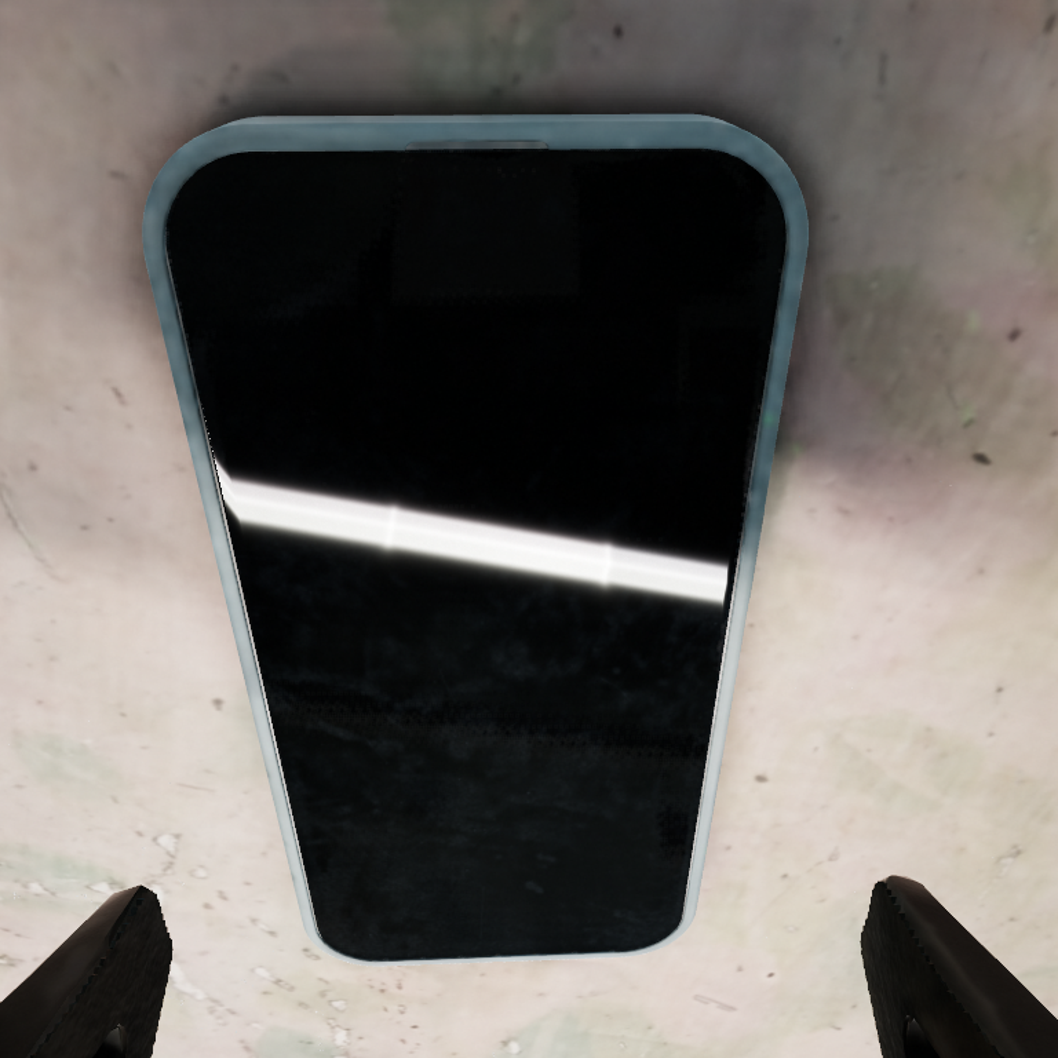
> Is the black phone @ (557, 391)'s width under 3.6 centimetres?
No
